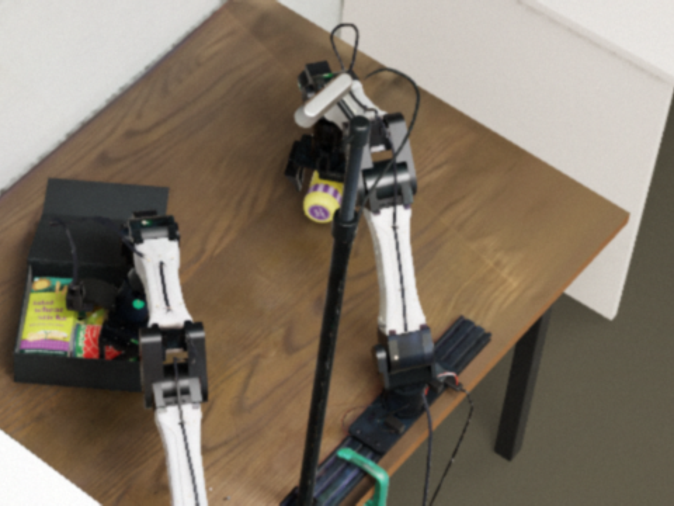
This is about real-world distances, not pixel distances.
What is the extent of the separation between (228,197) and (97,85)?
0.324 meters

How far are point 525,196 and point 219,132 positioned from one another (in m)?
0.529

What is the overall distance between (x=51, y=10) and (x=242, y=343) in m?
0.615

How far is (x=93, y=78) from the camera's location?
397.4cm

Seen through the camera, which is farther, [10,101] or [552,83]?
[552,83]

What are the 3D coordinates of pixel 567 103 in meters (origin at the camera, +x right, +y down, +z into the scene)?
(0.432, -0.280, 4.371)

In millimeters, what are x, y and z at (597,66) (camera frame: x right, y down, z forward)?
(475, -339, 4258)

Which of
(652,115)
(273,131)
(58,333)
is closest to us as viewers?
(58,333)

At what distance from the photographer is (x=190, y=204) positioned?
3.863 m

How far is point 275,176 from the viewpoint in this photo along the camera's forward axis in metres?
3.914

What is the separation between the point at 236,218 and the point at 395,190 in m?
0.493

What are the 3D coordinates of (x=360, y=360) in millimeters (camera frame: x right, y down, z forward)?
(37, 169, 3684)

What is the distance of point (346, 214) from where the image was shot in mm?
2913

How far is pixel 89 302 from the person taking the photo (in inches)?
138.83

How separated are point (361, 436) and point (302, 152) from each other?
0.504 metres

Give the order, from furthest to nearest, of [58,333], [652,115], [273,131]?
[652,115] → [273,131] → [58,333]

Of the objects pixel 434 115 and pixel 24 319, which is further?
pixel 434 115

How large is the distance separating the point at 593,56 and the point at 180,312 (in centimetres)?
124.4

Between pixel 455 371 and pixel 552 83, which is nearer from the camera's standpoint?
pixel 455 371

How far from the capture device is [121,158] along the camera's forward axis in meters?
3.917

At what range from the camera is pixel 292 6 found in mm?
4471

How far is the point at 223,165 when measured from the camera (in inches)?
154.41

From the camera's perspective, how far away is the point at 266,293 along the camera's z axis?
3.757m
